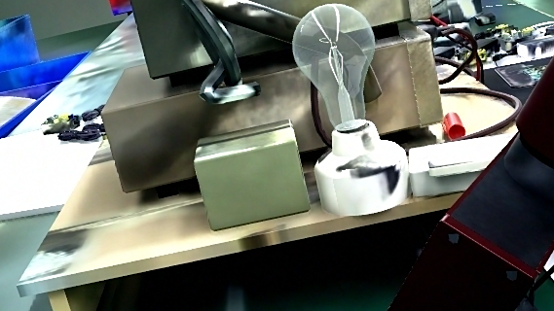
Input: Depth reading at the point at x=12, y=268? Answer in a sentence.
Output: Looking through the camera, the point at x=12, y=268 is about 992 mm away.
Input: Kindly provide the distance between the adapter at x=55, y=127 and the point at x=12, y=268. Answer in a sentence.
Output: In the real scene, the adapter at x=55, y=127 and the point at x=12, y=268 are separated by 621 mm, point to point.
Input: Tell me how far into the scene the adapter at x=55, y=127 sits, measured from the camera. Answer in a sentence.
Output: The distance between the lens and the adapter at x=55, y=127 is 1574 mm.
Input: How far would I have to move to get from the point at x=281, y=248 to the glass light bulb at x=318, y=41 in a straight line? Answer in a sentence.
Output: Between the point at x=281, y=248 and the glass light bulb at x=318, y=41, the distance is 291 mm.
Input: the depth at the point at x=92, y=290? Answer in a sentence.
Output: By my estimate, the point at x=92, y=290 is 835 mm from the camera.
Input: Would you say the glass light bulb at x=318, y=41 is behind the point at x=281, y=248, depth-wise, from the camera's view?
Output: no
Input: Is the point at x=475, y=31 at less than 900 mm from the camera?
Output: no
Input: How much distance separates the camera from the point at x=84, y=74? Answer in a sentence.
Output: Seen from the camera, the point at x=84, y=74 lies at a depth of 2224 mm.
